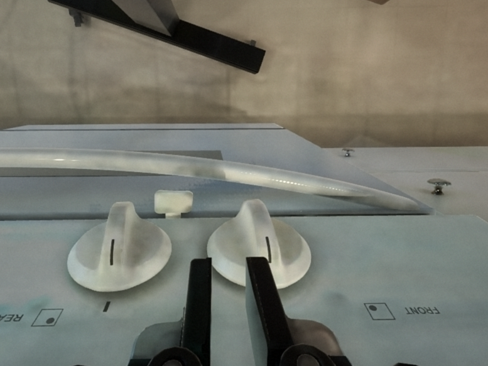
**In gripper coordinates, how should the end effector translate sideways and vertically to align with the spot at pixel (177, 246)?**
Left by 26 millimetres; down by 31 millimetres

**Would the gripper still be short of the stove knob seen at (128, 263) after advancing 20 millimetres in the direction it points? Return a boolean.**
True

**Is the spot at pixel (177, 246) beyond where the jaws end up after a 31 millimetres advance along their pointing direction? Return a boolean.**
True

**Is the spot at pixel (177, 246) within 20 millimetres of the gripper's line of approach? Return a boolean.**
False

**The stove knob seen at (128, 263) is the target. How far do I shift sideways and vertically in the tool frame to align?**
Left by 46 millimetres; down by 19 millimetres

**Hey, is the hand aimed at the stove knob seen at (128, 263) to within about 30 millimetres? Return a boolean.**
False

